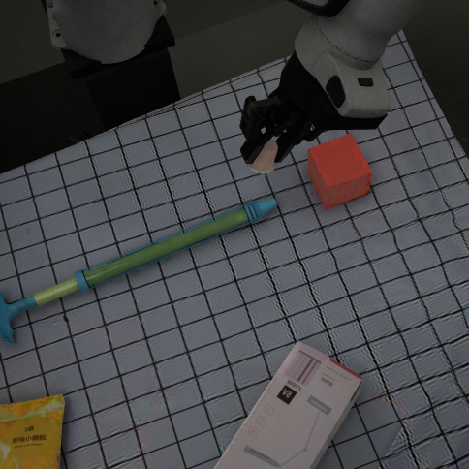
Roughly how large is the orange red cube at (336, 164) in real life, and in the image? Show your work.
True size ~ 9.6 cm
Endpoints: (327, 141), (351, 201)
Size in the image = sqrt((351 - 327)**2 + (201 - 141)**2) = 65 px
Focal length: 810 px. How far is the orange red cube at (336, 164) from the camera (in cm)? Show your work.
Depth = focal length * true size / size in the image = 810 * 9.6 / 65 = 119.6 cm
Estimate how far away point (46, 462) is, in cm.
101.7
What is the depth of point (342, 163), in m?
1.15
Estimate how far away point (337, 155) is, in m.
1.16
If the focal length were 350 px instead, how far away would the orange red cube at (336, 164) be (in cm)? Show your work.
Depth = focal length * true size / size in the image = 350 * 9.6 / 65 = 51.7 cm
